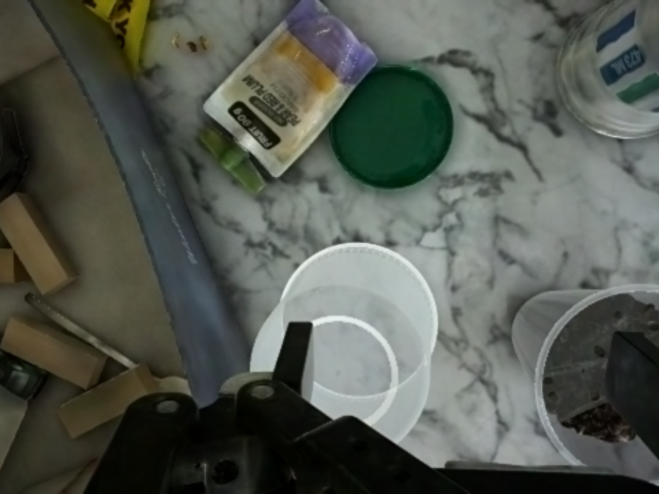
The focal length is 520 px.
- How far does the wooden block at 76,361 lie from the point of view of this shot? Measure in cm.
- roughly 38.9 centimetres
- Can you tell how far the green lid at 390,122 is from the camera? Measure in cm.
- roughly 37.2 centimetres
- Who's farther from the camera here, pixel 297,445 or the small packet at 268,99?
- the small packet at 268,99
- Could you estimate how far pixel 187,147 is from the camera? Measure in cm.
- roughly 39.2 centimetres
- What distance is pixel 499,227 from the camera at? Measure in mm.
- roughly 370 millimetres
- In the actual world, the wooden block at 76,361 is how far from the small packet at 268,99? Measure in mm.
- roughly 239 millimetres
